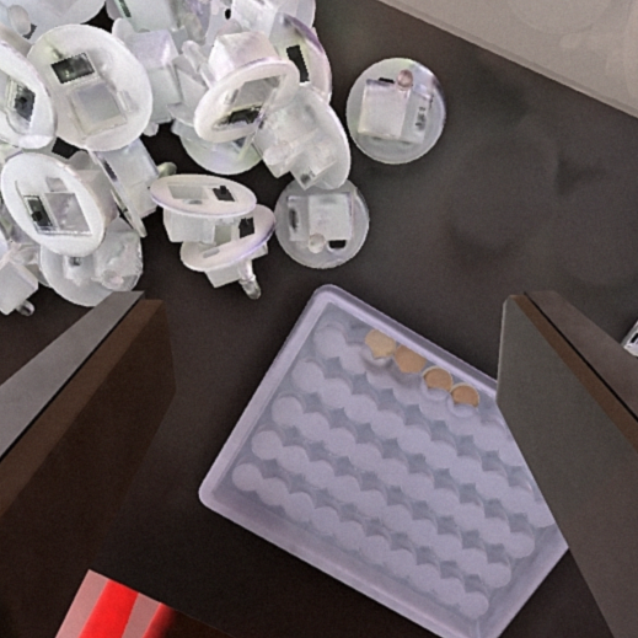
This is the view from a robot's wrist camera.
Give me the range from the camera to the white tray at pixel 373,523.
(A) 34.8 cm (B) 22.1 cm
B
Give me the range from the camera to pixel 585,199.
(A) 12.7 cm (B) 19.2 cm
B
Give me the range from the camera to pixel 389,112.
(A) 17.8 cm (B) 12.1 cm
A
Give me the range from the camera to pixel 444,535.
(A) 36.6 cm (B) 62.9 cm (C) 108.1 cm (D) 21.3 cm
D
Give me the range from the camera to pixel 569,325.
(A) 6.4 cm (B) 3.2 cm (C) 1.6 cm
A
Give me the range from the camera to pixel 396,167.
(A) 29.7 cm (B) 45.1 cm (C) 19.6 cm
C
